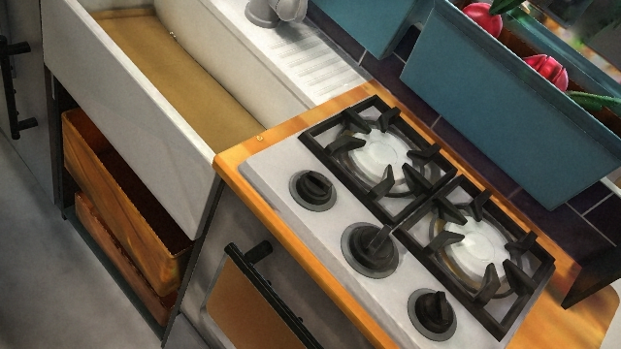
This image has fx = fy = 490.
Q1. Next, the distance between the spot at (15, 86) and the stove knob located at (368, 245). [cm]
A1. 71.3

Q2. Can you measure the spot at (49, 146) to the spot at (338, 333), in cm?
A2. 61.0

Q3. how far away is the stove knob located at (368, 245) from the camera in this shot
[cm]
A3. 44.5

